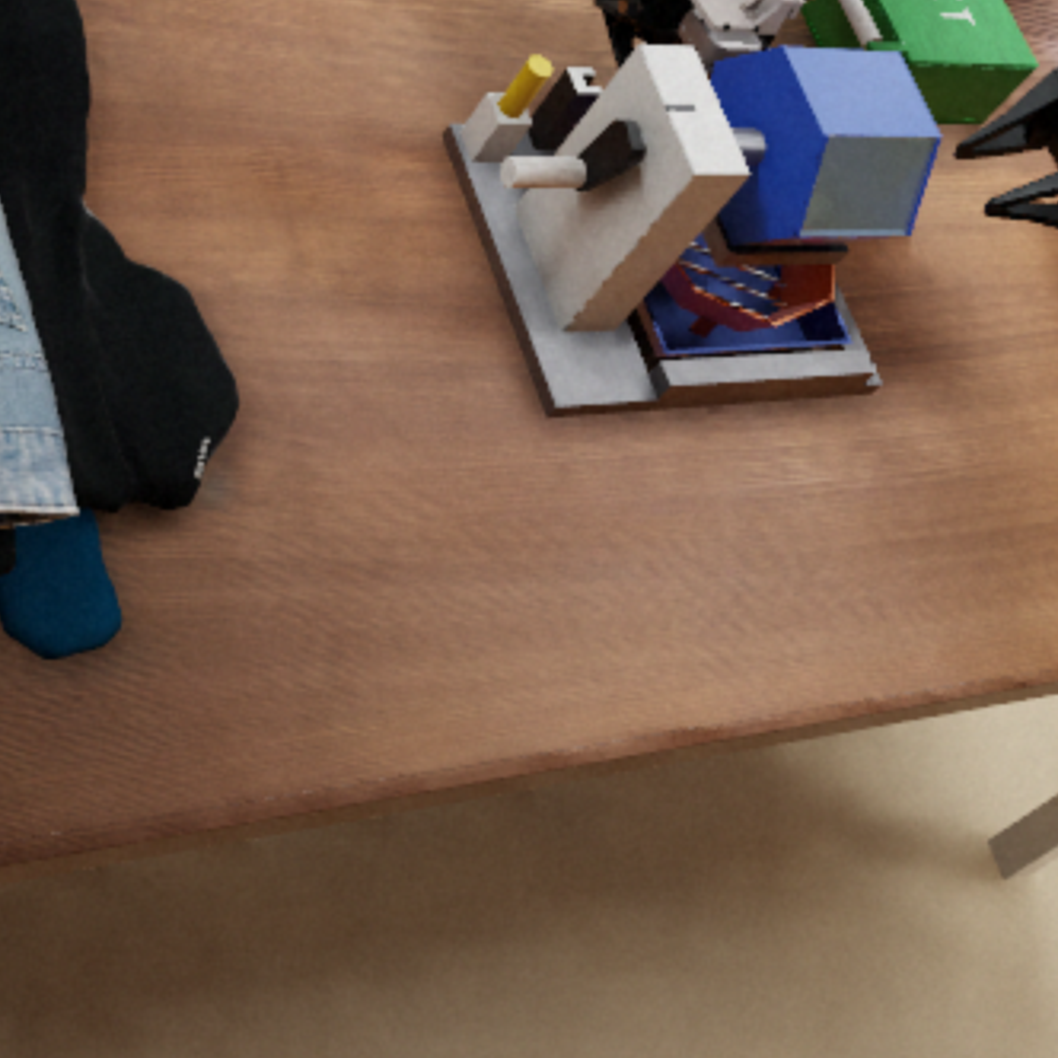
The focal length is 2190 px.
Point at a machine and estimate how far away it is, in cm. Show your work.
Location: (556, 192)
Edges: (481, 240), (917, 208)
Span in pixels = sqrt((917 - 481)^2 + (240 - 208)^2) = 437 px
True span ≈ 26.4 cm
Distance from the camera = focal length * true span / span in pixels = 2190 * 26.4 / 437 = 132.3 cm
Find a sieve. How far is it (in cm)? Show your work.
Location: (804, 297)
Edges: (672, 297), (825, 303)
Span in pixels = sqrt((825 - 672)^2 + (303 - 297)^2) = 153 px
True span ≈ 9.8 cm
Distance from the camera = focal length * true span / span in pixels = 2190 * 9.8 / 153 = 140.3 cm
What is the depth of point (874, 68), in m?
1.306
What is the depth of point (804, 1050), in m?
2.000
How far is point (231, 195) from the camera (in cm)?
125.8
